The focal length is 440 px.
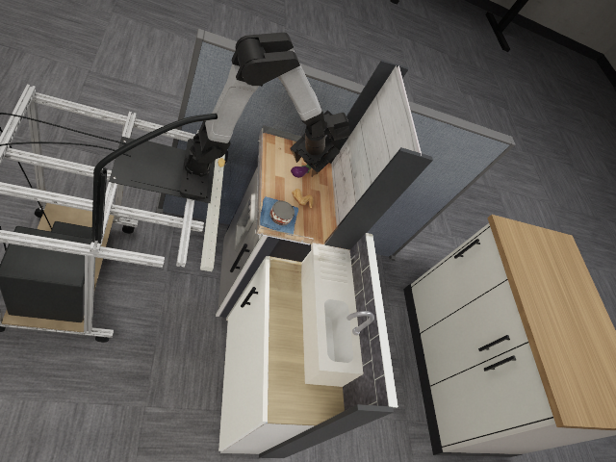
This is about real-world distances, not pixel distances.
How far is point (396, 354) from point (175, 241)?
1.052m

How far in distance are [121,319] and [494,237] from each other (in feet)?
4.507

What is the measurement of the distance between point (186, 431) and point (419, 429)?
35.94 inches

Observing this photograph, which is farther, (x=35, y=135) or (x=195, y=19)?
(x=195, y=19)

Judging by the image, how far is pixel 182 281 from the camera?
1701 millimetres

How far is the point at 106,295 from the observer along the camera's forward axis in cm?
156.0

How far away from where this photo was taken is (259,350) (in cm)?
120.1

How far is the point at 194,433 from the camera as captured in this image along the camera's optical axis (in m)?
1.431

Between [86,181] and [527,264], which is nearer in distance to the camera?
[527,264]

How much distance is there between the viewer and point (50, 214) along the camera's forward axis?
1548mm

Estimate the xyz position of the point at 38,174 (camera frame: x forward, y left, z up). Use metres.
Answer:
(1.433, 0.878, 0.184)

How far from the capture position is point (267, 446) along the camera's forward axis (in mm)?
1349

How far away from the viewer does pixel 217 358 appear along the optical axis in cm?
159.2

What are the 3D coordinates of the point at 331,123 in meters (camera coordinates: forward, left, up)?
(1.186, -0.064, 0.290)

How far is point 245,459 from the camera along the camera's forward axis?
144.9 cm

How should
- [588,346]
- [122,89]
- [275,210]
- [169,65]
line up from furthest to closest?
[169,65], [122,89], [588,346], [275,210]

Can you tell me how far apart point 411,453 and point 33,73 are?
89.15 inches
